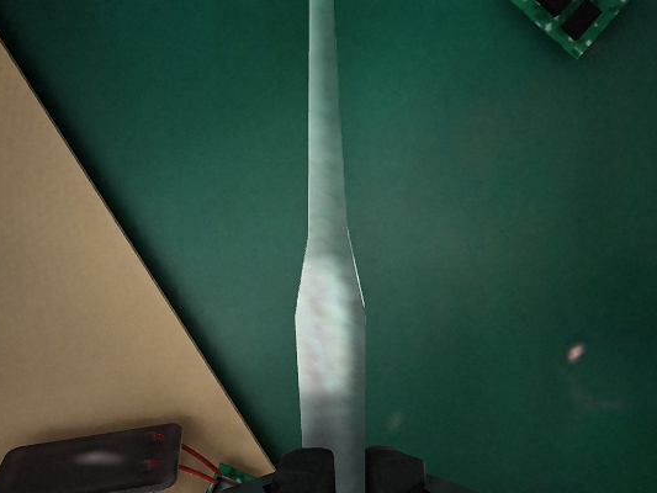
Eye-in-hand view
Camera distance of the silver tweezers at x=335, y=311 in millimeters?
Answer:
102
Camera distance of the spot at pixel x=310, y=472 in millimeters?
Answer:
99
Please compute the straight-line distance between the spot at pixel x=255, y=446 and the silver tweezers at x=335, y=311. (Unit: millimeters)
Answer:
135
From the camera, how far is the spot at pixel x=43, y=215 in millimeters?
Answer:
217
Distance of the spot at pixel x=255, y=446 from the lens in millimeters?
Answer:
225
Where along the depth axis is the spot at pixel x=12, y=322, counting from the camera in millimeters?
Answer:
221
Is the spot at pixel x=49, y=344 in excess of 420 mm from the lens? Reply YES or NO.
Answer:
NO.
